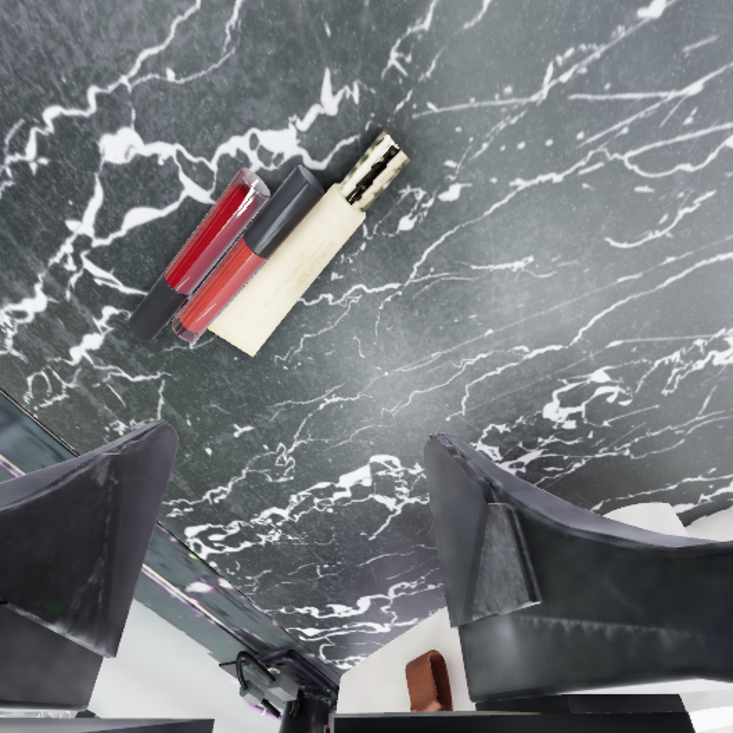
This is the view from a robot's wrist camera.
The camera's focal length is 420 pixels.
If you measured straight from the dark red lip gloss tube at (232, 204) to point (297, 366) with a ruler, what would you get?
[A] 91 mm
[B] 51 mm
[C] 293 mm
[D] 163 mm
[A]
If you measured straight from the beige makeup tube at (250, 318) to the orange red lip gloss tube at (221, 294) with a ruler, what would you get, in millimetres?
18 mm.
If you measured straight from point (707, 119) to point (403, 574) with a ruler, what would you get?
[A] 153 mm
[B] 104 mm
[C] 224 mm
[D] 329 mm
[D]
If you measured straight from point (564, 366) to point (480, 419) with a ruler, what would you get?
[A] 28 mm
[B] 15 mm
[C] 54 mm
[C]
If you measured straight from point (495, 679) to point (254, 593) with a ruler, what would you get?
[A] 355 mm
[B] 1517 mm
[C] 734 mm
[A]
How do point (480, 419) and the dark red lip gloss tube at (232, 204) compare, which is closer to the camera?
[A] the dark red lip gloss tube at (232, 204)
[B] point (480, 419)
[A]
